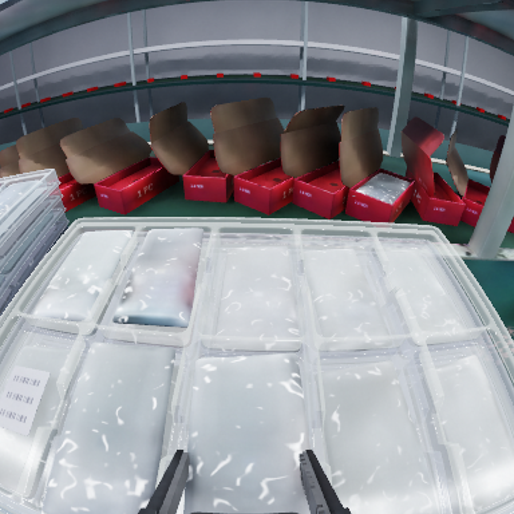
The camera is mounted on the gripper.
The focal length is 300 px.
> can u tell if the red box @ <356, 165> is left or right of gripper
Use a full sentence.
To bring the tool in line with the red box @ <356, 165>, nudge it right.
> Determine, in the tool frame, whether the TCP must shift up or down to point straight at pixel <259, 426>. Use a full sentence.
In the end effector's frame, the vertical direction toward pixel <259, 426> is up.
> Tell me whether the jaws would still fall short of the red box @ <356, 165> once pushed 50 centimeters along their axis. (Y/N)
N.
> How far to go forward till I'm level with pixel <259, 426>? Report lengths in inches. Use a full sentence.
In the pointing direction, the distance still to close between the jaws and pixel <259, 426> is 0.4 inches.
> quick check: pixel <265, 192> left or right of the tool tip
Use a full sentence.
Relative to the gripper, pixel <265, 192> is on the right.
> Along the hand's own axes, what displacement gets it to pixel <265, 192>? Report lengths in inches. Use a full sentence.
Measured from the fingertips in the end effector's frame, pixel <265, 192> lies 1.1 inches to the right, 8.9 inches up and 10.3 inches forward.
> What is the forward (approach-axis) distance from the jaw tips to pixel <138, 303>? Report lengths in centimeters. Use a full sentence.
The forward offset of pixel <138, 303> from the gripper's fingertips along the gripper's pointing direction is 7.6 centimeters.
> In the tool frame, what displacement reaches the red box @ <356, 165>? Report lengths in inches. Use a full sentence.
Measured from the fingertips in the tool frame, the red box @ <356, 165> lies 6.7 inches to the right, 10.8 inches up and 10.3 inches forward.
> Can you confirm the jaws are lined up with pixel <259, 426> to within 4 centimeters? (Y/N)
Y.
